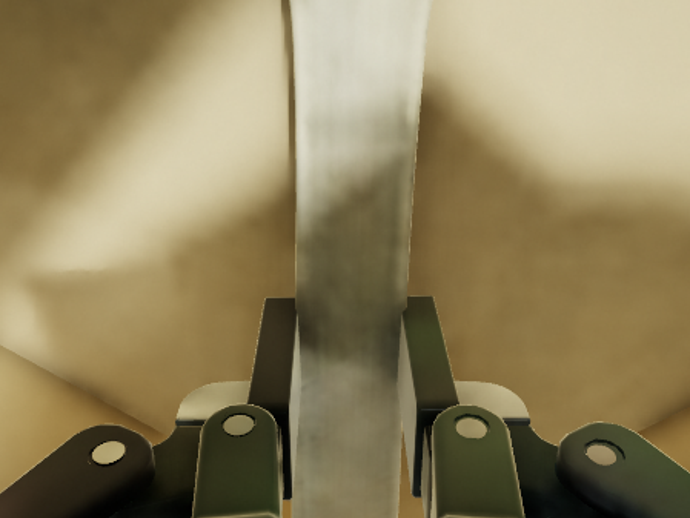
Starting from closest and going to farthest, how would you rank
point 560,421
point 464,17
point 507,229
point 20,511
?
1. point 20,511
2. point 464,17
3. point 507,229
4. point 560,421

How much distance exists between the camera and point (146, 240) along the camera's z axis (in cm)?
17.9

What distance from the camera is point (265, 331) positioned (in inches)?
5.39

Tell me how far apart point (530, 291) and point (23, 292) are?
0.444 feet

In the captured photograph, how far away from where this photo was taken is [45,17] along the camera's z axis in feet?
0.473

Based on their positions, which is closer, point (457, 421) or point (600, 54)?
point (457, 421)

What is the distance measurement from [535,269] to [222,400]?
8.9 cm

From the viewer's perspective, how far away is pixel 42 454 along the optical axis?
19.9cm

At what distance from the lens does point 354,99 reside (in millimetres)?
117

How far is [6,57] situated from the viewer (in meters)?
0.150

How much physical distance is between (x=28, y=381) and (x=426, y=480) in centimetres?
14.0

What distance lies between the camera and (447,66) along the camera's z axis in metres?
0.144

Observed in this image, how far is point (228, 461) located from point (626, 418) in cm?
14.5

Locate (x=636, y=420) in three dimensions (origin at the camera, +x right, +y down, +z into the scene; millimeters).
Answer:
(84, 47, 208)

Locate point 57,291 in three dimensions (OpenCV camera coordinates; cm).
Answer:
(-7.8, 0.9, 19.3)

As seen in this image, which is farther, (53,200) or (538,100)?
(53,200)

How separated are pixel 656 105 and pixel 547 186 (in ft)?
0.090

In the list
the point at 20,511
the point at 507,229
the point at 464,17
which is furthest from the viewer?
the point at 507,229

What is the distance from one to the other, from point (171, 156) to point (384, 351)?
66 mm

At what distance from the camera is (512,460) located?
104 mm

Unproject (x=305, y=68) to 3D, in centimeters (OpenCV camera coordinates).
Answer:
(-0.6, -3.0, 11.4)

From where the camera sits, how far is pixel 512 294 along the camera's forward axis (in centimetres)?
18.1

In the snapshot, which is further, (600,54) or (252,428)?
(600,54)
